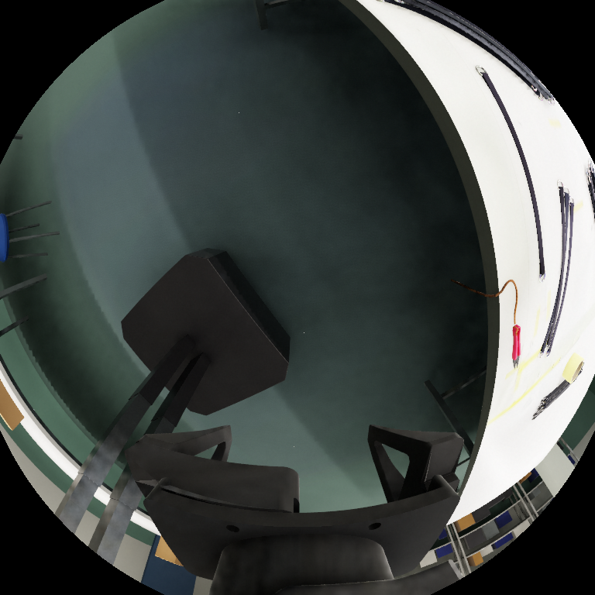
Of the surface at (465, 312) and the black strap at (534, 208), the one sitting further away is the surface at (465, 312).
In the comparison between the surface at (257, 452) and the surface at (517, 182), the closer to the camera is the surface at (517, 182).
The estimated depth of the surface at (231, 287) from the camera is 29.7 inches.
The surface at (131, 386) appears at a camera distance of 48.4 inches.
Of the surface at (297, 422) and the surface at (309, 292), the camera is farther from the surface at (297, 422).
